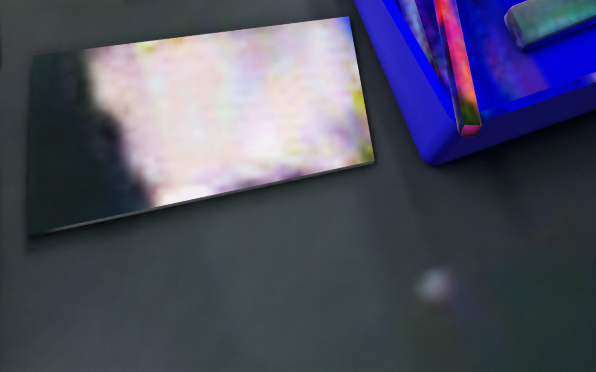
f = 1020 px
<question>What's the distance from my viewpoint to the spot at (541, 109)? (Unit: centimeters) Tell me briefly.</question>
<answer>Estimated at 33.0 cm.</answer>
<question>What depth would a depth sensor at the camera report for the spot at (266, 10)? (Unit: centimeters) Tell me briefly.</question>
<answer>The camera is 37.4 cm from the spot at (266, 10).</answer>
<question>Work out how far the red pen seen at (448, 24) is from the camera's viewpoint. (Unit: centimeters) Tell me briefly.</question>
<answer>Depth: 32.7 cm.</answer>
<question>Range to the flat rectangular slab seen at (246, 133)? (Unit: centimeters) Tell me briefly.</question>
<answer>Somewhere near 35.6 cm.</answer>
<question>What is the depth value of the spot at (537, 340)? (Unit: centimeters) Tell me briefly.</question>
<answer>34.8 cm.</answer>
